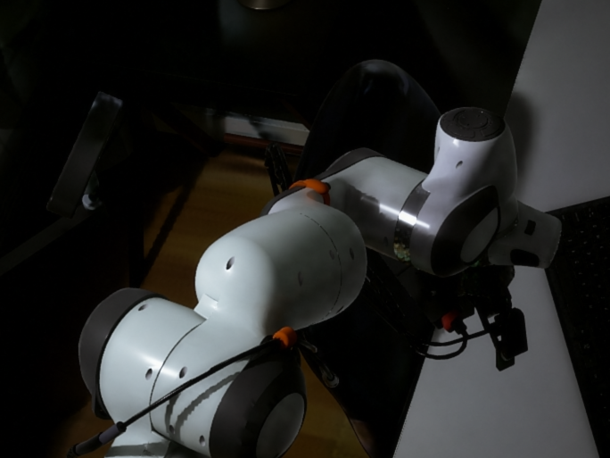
How far off is the surface at (27, 327) from the surface at (318, 78)?

73 cm

Roughly how far is the surface at (260, 363) from the surface at (471, 432) in the actual scene?

87 cm

I need to know which is nearer the camera, the surface at (455, 95) or the surface at (471, 432).

the surface at (471, 432)

Where along the depth axis is the surface at (27, 327), counting from the camera?

344 cm

depth of the surface at (260, 363)

155 cm

What's the 3D distance the surface at (157, 20) to the surface at (367, 345)?

86 cm

Depth check: is the surface at (157, 20) in front of the surface at (367, 345) from the camera's point of view? Return a boolean.

false

